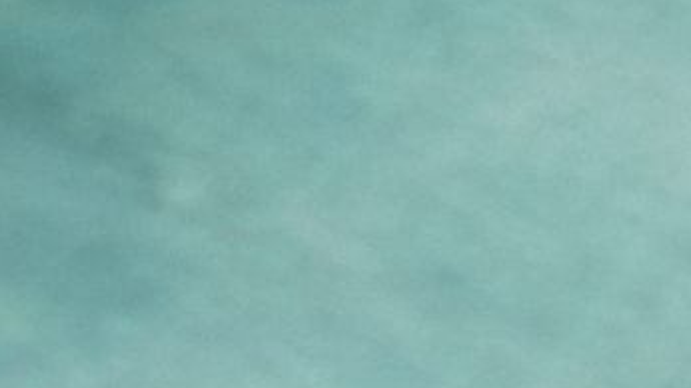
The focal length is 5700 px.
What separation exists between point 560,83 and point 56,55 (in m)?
0.121

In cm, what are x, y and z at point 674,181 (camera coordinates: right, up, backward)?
(7.8, 0.3, -135.0)

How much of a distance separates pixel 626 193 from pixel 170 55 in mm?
114

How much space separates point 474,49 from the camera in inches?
54.03

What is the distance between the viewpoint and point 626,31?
1.381 meters

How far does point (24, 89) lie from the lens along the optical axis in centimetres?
134.9

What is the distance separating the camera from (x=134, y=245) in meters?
1.320

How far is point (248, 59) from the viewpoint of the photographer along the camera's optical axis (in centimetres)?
136.3

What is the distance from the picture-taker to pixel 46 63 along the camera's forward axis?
53.36 inches

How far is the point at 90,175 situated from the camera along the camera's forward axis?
1.333 meters

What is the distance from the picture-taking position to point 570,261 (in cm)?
133.1

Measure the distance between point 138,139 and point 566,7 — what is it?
11.5 centimetres

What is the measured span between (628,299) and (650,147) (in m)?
0.049

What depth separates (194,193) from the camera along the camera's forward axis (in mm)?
1333

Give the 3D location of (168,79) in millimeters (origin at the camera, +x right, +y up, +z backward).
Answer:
(-42, 27, -1356)

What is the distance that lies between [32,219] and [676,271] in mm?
150

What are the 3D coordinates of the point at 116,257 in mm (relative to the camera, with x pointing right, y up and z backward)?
(-53, -15, -1318)

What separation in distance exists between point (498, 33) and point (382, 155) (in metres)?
0.051
